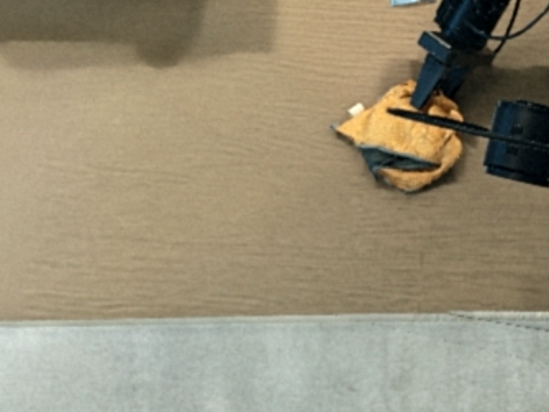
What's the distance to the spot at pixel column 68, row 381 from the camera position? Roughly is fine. About 9 ft
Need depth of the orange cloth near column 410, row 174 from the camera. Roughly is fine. About 10 ft
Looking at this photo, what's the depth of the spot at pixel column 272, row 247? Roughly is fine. About 9 ft
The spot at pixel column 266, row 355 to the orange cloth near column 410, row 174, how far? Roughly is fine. About 1 ft
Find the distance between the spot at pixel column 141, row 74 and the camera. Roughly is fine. About 10 ft
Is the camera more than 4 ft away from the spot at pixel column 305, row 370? Yep
